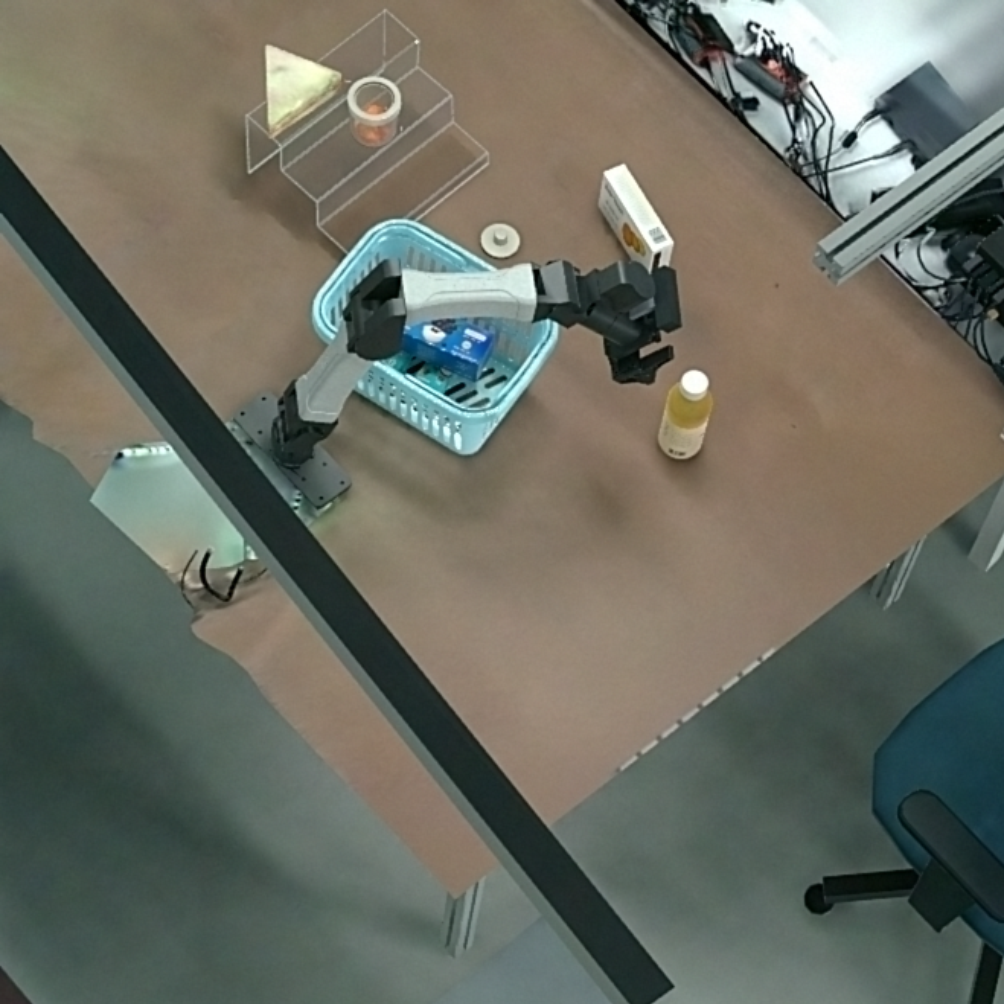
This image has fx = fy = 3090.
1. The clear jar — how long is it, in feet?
0.4 ft
